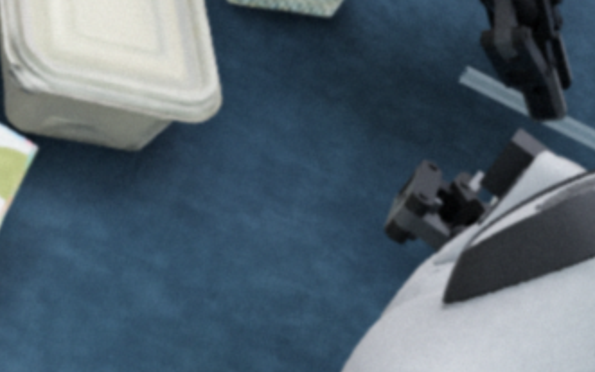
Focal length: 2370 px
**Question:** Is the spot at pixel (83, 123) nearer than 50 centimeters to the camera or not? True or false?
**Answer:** False.

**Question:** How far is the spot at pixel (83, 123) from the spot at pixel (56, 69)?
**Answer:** Around 6 centimeters.

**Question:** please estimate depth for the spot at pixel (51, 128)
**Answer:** Around 124 centimeters.

